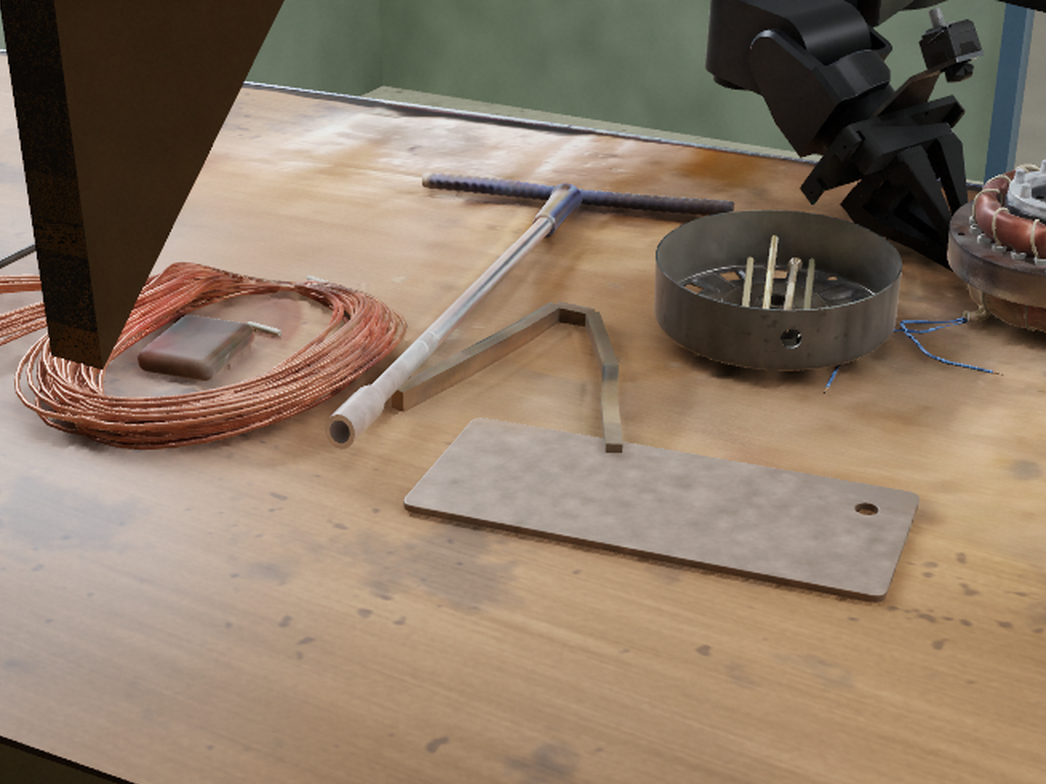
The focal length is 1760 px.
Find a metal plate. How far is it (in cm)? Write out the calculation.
Pixel: (773, 528)
Endpoints: (438, 459), (903, 549)
Apparent span = sqrt((903 - 438)^2 + (549 - 459)^2) = 474 px
True span: about 23.4 cm
Distance from the camera = focal length * true span / apparent span = 1760 * 23.4 / 474 = 86.9 cm
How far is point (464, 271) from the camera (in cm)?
112.6
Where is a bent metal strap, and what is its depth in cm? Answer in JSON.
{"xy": [418, 384], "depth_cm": 95.8}
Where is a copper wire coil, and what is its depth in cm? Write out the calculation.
Pixel: (189, 279)
Endpoints: (28, 407), (369, 294)
Apparent span = sqrt((369 - 28)^2 + (407 - 294)^2) = 359 px
True span: about 20.7 cm
Distance from the camera = focal length * true span / apparent span = 1760 * 20.7 / 359 = 101.5 cm
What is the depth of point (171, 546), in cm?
83.7
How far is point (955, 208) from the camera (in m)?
1.11
